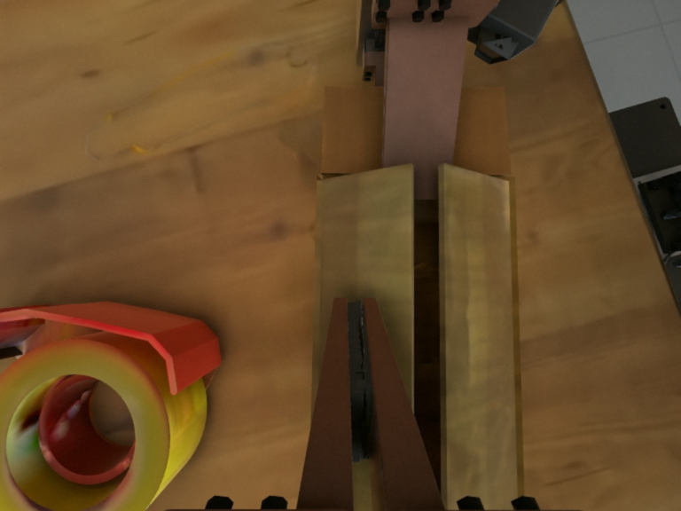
Prompt: In this picture, how far from the camera is the surface at (468, 288)? Measure in metres.
Response: 0.112 m

Prompt: Which is nearest the camera out of the surface at (441, 272) and the surface at (44, 160)?
Response: the surface at (441, 272)

Prompt: In terms of distance to the camera, which is greater: the surface at (379, 117) or the surface at (665, 138)?
Response: the surface at (665, 138)

